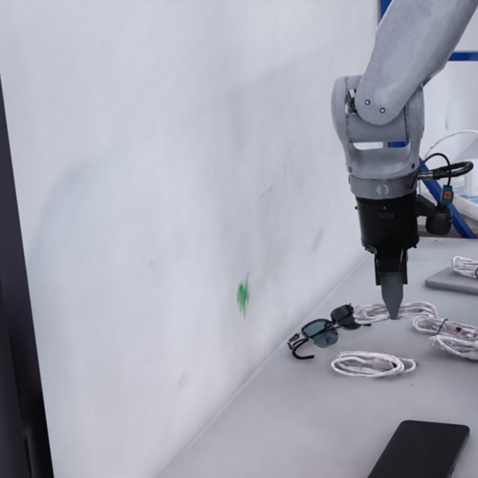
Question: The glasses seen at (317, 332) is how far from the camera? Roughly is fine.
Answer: Depth: 1.5m.

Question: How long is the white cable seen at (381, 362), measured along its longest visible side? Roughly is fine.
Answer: Maybe 0.1m.

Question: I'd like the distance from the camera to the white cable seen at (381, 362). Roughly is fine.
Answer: About 1.4m.

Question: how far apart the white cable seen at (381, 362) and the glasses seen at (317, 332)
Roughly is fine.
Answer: 0.1m or so.

